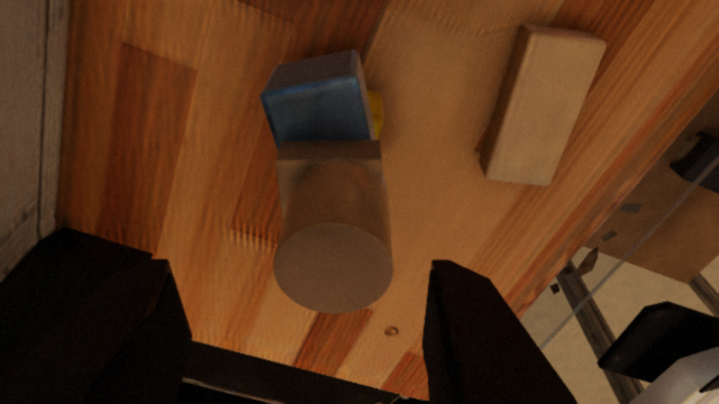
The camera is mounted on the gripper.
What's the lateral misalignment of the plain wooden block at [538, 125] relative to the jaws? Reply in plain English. 8.2 cm right, approximately.
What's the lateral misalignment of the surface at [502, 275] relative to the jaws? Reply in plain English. 8.8 cm right, approximately.
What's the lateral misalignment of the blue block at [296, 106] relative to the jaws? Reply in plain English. 0.7 cm left, approximately.
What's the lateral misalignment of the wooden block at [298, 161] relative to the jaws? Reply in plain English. 0.6 cm left, approximately.
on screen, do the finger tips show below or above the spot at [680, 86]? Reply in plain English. The finger tips appear below the spot at [680, 86] in the picture.
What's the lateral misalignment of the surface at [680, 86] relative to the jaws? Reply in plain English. 14.3 cm right, approximately.
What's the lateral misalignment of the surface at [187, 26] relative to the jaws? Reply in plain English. 5.5 cm left, approximately.
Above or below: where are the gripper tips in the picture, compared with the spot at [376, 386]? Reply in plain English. In the picture, the gripper tips are above the spot at [376, 386].
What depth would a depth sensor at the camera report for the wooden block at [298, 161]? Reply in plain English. The camera is 13.1 cm from the wooden block at [298, 161].
